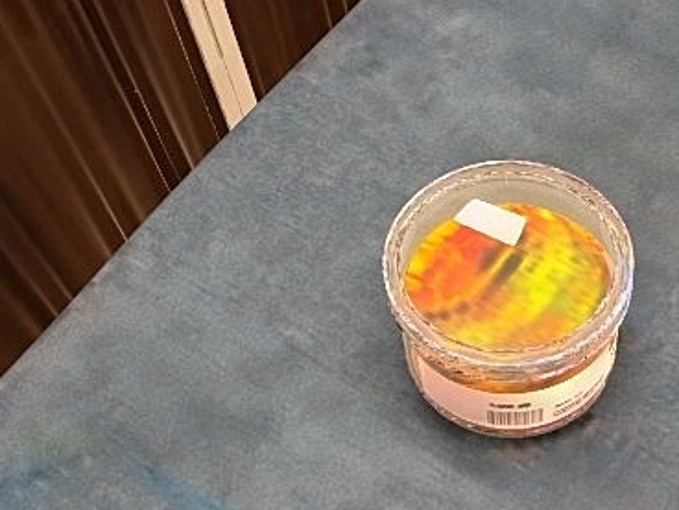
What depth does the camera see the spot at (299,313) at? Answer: 17.6 inches from the camera.
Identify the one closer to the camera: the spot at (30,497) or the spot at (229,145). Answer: Looks like the spot at (30,497).
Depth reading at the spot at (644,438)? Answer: 15.5 inches.
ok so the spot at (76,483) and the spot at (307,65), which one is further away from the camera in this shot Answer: The spot at (307,65) is farther.
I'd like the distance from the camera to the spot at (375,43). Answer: Around 20.8 inches.
